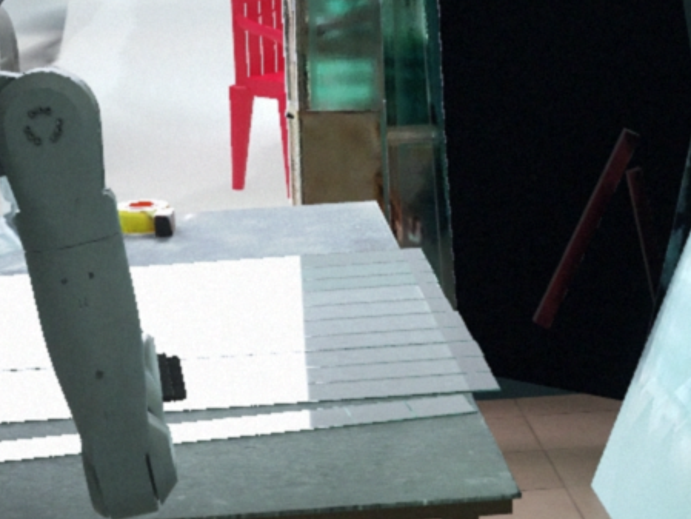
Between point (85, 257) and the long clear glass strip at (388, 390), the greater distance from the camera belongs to the long clear glass strip at (388, 390).
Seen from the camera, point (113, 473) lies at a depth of 2.62 m.
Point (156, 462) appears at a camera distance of 2.64 m.
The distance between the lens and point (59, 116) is 2.52 m.
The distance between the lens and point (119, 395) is 2.58 m.
